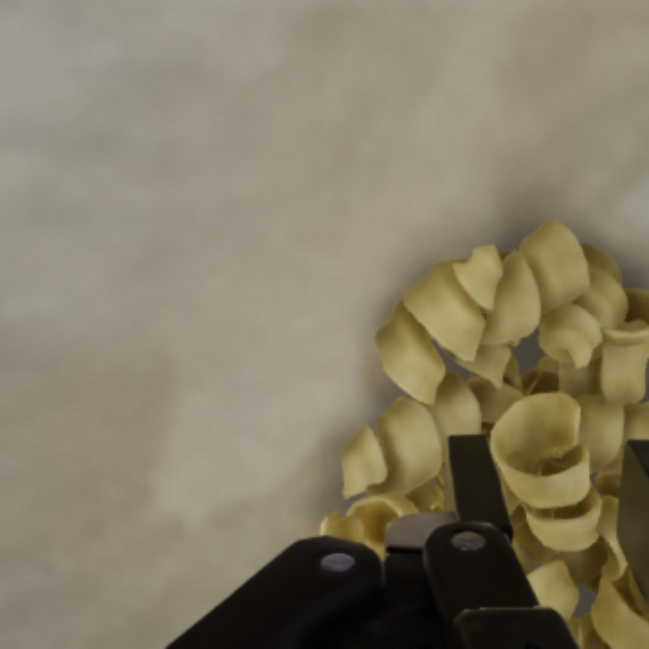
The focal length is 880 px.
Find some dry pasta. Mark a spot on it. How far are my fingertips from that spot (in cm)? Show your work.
Where the fingertips would meet: at (551, 483), depth: about 16.8 cm
Dry pasta: at (568, 534), depth: about 19.8 cm
Forward = object depth - fingertip depth = 19.8 - 16.8 = 3.0 cm
Right of the fingertips: about 1.0 cm
Down from the fingertips: about 1.7 cm
Straight-line distance = sqrt(forward^2 + right^2 + down^2) = sqrt(3.0^2 + 1.0^2 + 1.7^2) = 3.6 cm
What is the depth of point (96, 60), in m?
0.10
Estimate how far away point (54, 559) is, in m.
0.14
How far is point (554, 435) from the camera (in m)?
0.20
